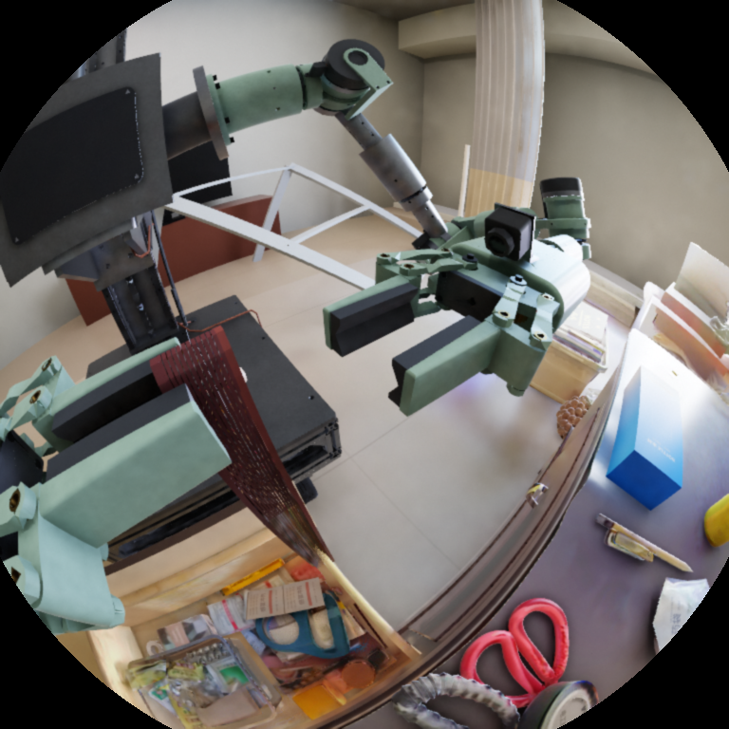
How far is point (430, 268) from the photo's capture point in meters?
0.152

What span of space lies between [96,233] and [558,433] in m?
1.241

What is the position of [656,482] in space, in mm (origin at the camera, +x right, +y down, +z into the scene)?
(281, 114, 151)

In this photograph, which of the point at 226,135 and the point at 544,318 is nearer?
the point at 544,318

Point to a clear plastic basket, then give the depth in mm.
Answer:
[232, 646], 236 mm

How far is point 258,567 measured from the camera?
1.233 feet

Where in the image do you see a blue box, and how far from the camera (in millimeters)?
(647, 404), 205 millimeters

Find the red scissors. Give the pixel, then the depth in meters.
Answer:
[515,638], 0.107 meters

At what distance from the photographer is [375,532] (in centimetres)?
62.9

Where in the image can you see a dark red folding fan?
[234, 474]

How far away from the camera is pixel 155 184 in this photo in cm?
23.6

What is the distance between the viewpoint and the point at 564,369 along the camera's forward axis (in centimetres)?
84.7

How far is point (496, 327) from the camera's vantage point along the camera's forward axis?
115mm

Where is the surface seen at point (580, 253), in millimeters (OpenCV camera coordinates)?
(241, -124, 236)

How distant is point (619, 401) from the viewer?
0.273 m

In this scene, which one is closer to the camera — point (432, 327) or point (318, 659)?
point (318, 659)

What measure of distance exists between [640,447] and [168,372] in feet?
1.096

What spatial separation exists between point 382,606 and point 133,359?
2.312ft

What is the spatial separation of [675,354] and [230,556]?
1.282 meters

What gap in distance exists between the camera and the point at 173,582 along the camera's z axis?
10.33 inches

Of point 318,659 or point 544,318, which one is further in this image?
point 318,659
